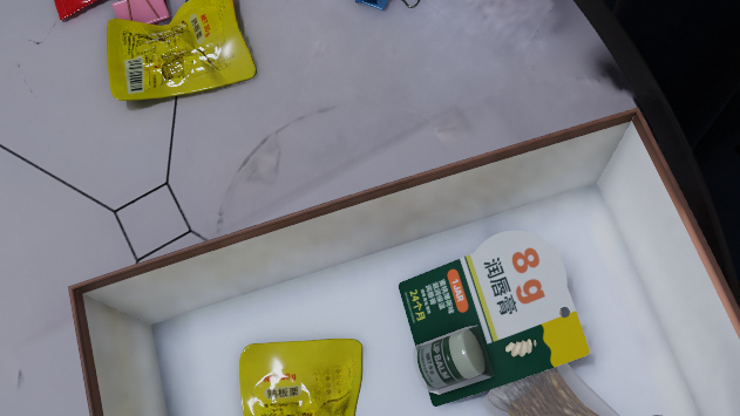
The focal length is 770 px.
In this picture, how far from the camera is the lip balm package at (x=510, y=279)? Tell me briefly.
500 millimeters.

In this photo, does the pink binder clip at (x=134, y=11) lie less than 1300 millimeters from the point the shot was taken from? (Y/N)
Y

Nearer to camera: the yellow snack packet at (x=134, y=67), or pixel (x=727, y=361)? Tell me briefly.
It's pixel (x=727, y=361).

Say how far the lip balm package at (x=510, y=279) is from the yellow snack packet at (x=134, y=67). Tell me briefly.
Roughly 334 millimeters.

Along the viewing direction, how far away is the blue binder clip at (x=378, y=5)? Tell me briefly.
The depth is 617 millimeters.

